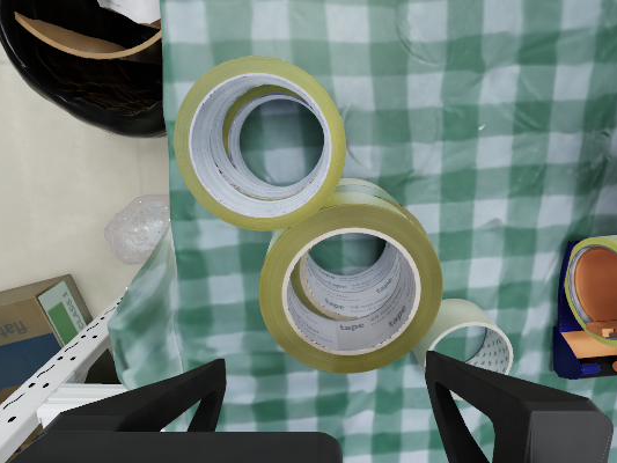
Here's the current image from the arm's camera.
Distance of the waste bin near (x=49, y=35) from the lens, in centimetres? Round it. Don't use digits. forty-eight centimetres
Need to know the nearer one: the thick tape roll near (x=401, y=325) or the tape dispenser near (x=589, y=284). the thick tape roll
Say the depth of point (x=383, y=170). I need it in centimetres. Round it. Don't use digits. thirty-three centimetres
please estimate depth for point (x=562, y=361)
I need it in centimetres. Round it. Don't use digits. thirty-six centimetres
